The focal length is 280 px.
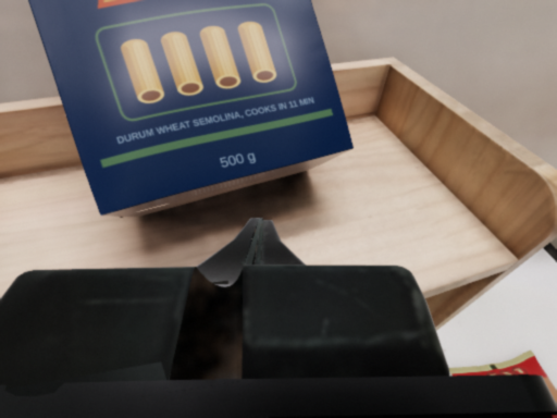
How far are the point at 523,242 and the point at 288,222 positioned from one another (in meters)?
0.153

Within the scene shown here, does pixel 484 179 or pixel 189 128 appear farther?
pixel 484 179

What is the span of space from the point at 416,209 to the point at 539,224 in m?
0.070

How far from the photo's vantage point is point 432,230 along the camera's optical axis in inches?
7.99

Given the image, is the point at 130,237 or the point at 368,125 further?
the point at 368,125

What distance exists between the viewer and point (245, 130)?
0.508ft

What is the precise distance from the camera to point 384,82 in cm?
27.5

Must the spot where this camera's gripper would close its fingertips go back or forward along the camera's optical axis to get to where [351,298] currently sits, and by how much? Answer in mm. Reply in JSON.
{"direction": "back", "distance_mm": 111}

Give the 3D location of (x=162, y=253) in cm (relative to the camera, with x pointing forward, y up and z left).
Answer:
(18.6, -2.9, 7.6)

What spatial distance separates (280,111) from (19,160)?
21.4 centimetres

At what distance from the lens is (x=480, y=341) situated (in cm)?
56.8

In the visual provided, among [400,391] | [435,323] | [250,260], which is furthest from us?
[435,323]

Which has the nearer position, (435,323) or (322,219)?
(322,219)

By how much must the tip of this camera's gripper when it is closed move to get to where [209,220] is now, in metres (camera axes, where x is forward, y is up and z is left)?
(0.061, -0.004, 0.040)

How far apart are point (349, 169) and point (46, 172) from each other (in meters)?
0.253

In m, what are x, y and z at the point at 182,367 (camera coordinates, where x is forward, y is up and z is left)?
(0.031, -0.017, 0.011)

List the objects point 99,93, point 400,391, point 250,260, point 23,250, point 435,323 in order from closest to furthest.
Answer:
point 400,391 → point 250,260 → point 99,93 → point 23,250 → point 435,323

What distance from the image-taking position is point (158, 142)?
14.4 cm

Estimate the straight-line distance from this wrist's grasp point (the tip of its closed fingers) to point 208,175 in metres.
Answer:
0.035

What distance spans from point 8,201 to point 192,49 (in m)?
0.186

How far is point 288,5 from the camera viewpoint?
0.162m

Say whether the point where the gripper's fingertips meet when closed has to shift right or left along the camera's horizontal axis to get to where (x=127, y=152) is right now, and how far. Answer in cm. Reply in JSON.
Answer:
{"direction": "left", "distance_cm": 6.5}

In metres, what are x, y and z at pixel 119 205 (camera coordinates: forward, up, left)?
(0.138, 0.002, 0.078)

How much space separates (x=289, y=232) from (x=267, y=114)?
0.081 metres

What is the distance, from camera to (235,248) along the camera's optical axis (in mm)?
100

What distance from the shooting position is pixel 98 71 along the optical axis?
5.51 inches

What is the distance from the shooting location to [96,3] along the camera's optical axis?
14.1 centimetres
